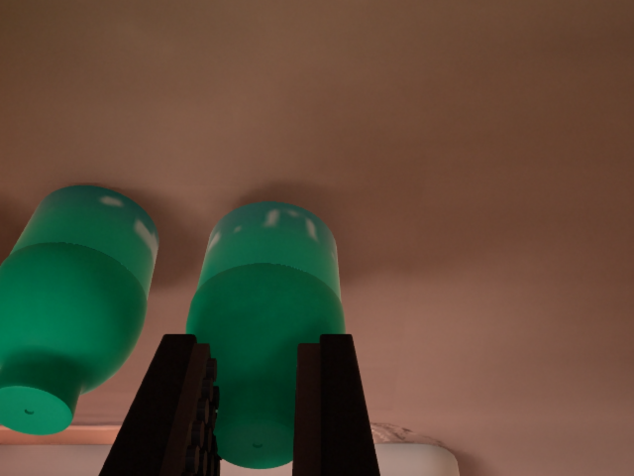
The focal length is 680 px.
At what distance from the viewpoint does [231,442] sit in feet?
0.308

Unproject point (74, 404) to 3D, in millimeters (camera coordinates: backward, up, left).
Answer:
(-102, -25, 36)

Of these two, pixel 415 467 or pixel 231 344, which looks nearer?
pixel 231 344

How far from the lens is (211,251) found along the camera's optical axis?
114 millimetres

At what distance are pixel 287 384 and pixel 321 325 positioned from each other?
10mm

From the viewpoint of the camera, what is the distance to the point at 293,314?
98 mm

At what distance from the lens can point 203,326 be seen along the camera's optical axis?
100 mm

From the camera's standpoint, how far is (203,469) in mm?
83

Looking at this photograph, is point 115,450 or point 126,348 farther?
point 126,348

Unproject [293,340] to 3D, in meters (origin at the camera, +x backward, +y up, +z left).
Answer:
(-0.097, -0.015, 0.003)

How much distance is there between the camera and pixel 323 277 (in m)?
0.108

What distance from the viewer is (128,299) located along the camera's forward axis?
111 millimetres

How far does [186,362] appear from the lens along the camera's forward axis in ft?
0.292

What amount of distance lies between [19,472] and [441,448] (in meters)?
0.109

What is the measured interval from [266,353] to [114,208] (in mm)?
44

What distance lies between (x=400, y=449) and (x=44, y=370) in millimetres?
105
